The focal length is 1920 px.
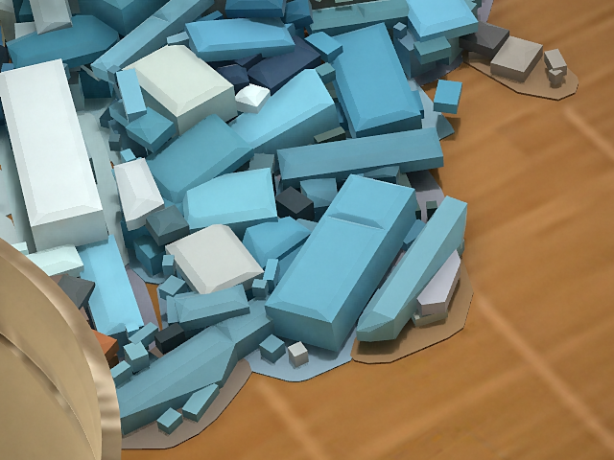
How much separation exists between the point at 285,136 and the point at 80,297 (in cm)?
7.1

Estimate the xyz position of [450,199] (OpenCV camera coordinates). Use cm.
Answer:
(3.4, -0.7, 45.9)

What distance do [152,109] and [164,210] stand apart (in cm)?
3.0

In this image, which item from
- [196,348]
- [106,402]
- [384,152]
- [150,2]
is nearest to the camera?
[106,402]

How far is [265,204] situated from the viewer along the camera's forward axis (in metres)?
0.461

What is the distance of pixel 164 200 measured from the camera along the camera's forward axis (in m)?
0.467

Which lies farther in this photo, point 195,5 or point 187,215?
point 195,5

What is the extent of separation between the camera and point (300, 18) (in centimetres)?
49.9

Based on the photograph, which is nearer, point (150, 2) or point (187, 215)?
point (187, 215)

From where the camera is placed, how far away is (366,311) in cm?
44.0

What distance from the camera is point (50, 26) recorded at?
502 mm

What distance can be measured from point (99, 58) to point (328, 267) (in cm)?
9.1

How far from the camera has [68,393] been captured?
34.6 cm

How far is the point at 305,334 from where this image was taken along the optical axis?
442 millimetres

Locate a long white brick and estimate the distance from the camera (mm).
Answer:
(52,217), 453 mm

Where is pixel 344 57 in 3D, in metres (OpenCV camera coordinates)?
(0.010, -0.045, 0.497)

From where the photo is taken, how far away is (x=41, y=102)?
0.482 meters

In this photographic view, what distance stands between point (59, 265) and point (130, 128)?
0.135 feet
